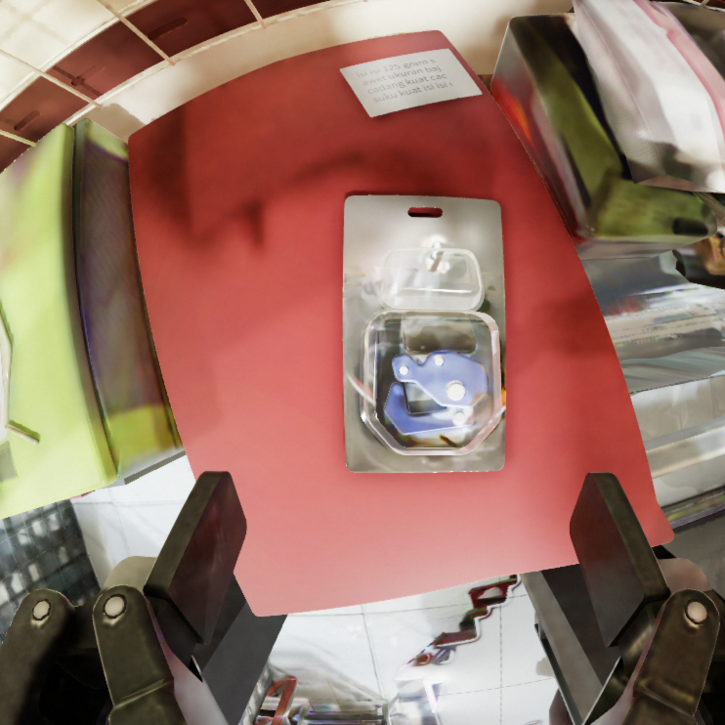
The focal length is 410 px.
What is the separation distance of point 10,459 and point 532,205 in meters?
0.318

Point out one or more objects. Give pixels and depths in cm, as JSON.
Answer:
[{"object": "wire rack", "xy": [254, 11], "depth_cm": 13.6}, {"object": "grey blister pack", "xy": [413, 290], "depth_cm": 17.0}]

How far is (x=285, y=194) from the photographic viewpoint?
0.202 meters

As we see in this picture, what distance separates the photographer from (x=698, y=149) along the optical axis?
0.349ft

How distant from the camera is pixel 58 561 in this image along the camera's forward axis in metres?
1.146

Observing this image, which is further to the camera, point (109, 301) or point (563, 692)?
point (563, 692)

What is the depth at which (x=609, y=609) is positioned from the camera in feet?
0.202

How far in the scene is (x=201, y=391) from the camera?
205 millimetres

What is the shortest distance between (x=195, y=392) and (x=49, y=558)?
159.1cm

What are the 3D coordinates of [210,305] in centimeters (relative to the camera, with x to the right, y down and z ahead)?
(-8.0, -3.1, 20.5)

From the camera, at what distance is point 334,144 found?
199 mm

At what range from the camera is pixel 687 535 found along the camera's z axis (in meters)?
0.887

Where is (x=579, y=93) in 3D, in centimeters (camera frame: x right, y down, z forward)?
(11.1, -15.3, 16.8)

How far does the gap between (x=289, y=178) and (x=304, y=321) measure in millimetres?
79

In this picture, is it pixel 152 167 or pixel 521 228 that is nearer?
pixel 521 228

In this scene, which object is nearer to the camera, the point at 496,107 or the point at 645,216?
the point at 645,216

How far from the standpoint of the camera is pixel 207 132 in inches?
8.17

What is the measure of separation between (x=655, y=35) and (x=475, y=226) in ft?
0.455
